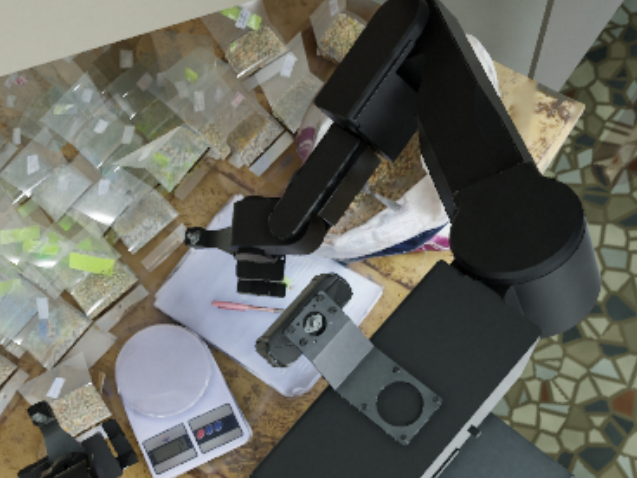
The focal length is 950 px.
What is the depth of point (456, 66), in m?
1.021
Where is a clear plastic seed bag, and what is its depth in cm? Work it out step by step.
Position in the image: (127, 201)
Edges: (95, 184), (157, 232)
Size in the image = sqrt((157 - 95)**2 + (232 - 184)**2) = 78 px
Physical size ~ 12.7 cm
Depth = focal length * physical size / size in the image = 950 * 12.7 / 78 = 154.7 cm
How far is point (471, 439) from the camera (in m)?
0.912
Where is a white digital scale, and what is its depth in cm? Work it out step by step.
Position in the image: (199, 406)
Edges: (142, 329), (206, 462)
Size in the image = sqrt((206 - 142)**2 + (462 - 329)**2) = 148 px
Physical size ~ 23.1 cm
Depth = focal length * physical size / size in the image = 950 * 23.1 / 148 = 148.3 cm
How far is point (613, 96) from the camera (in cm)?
238.1
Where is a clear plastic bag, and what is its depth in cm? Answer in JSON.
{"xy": [94, 123], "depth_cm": 156.3}
